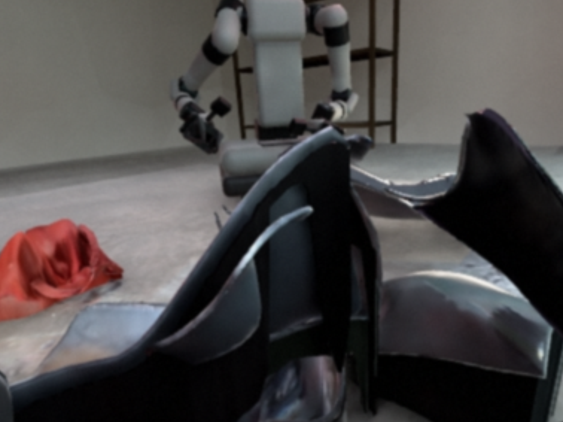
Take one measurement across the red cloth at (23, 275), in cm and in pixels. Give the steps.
Physical span ≈ 12.8 cm
Endpoints: (9, 240), (38, 311)
Span in the image = sqrt((38 - 9)^2 + (311 - 240)^2) = 77 px
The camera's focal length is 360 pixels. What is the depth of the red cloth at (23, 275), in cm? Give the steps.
Distance = focal length * physical span / span in the image = 360 * 12.8 / 77 = 59.8 cm
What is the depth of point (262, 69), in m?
1.234
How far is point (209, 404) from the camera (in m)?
0.201
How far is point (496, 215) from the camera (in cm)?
22.0
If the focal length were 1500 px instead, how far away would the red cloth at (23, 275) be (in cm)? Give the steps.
Distance = focal length * physical span / span in the image = 1500 * 12.8 / 77 = 249.4 cm
